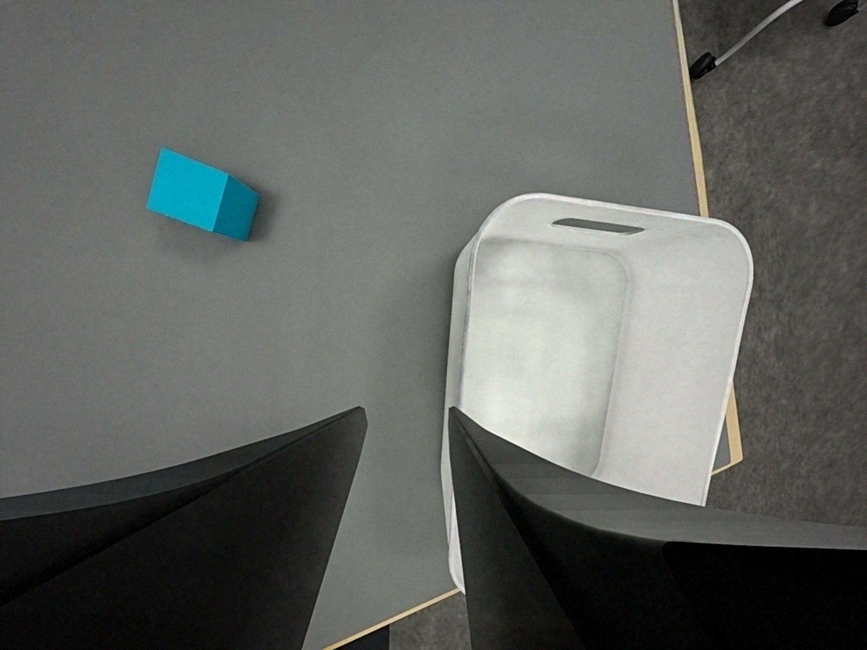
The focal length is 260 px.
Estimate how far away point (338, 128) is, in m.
0.210
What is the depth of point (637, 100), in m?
0.241
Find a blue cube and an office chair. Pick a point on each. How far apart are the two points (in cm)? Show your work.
Blue cube: at (179, 174), depth ≈ 16.5 cm
Office chair: at (701, 65), depth ≈ 97.6 cm
Difference in the image plane ≈ 148.1 cm
Depth difference = 97.6 - 16.5 = 81.1 cm
Distance = sqrt(difference in the image plane^2 + depth difference^2) = sqrt(148.1^2 + 81.1^2) = 168.9 cm
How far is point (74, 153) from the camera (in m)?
0.188
